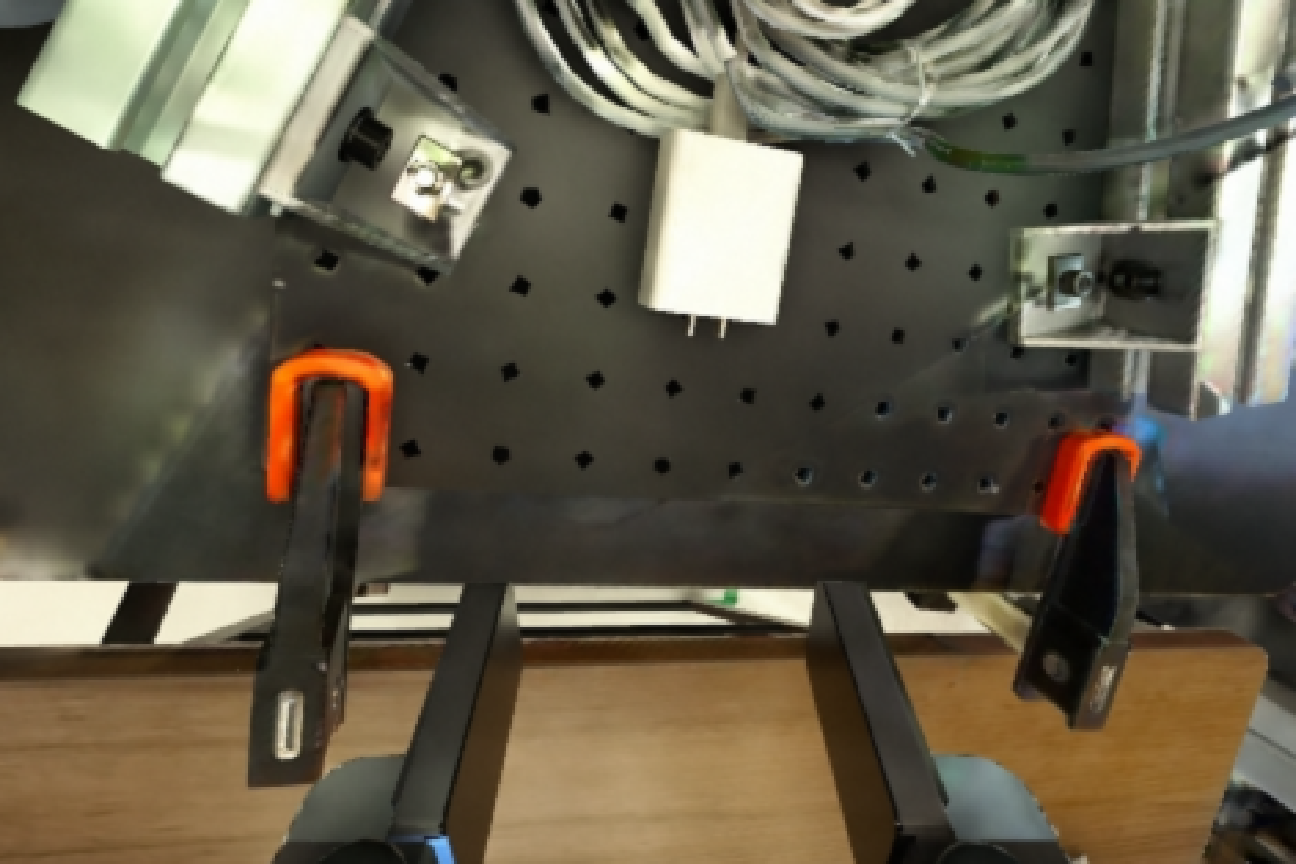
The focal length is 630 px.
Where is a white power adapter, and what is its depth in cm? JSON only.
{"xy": [727, 210], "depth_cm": 17.0}
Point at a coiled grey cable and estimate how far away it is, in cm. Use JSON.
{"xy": [964, 45], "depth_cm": 17.9}
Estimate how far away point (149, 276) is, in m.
0.167
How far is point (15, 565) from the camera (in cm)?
17.1
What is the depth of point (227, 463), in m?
0.180
